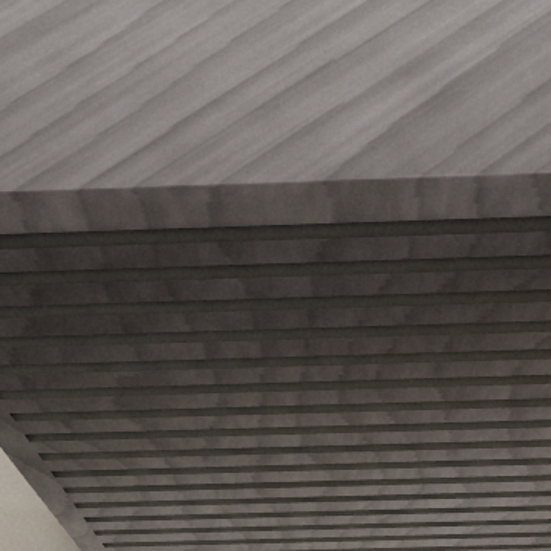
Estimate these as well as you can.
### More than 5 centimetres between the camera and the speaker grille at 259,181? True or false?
true

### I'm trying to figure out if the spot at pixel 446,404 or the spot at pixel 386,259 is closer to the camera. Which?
spot at pixel 386,259

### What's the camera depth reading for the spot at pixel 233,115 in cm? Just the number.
9.0

